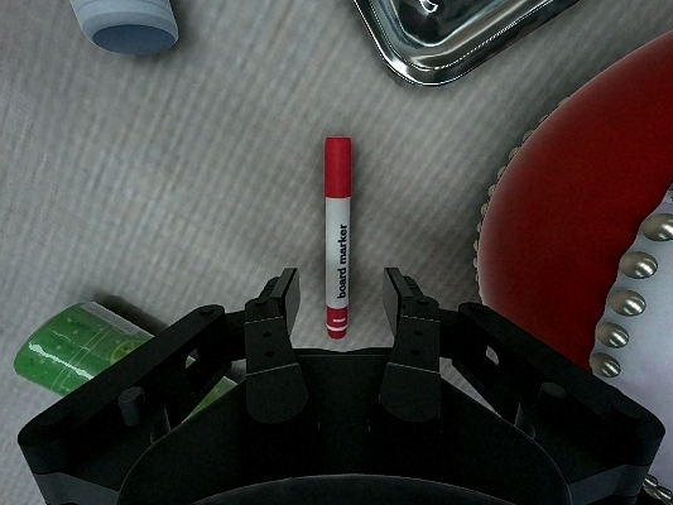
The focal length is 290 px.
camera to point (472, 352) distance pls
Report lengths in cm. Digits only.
10.6
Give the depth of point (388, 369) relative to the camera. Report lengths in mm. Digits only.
66
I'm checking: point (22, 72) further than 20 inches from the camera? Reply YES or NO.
NO
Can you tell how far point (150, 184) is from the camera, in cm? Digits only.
20.2
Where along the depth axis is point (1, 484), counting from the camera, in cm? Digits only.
29.3
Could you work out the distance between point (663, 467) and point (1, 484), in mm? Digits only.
507
